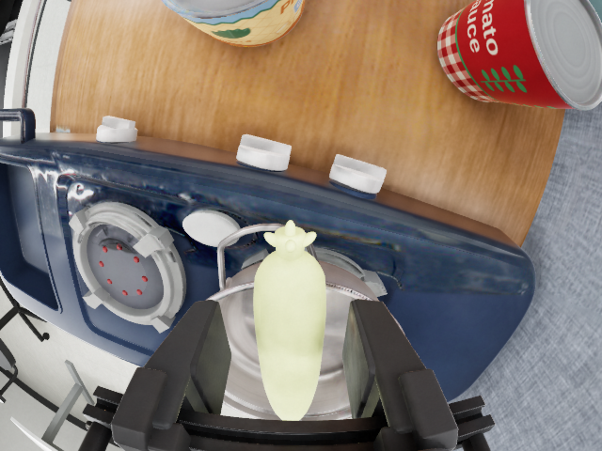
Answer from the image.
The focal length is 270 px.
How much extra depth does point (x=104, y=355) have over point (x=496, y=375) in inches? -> Around 43.8 inches.
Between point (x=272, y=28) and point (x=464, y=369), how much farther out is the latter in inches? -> Around 2.3 inches.
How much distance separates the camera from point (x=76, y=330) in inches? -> Around 6.4 inches.
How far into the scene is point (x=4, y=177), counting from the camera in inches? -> Around 5.5 inches.
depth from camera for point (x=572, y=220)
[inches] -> Around 5.2 inches.
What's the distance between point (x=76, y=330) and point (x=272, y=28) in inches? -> Around 10.3 inches.
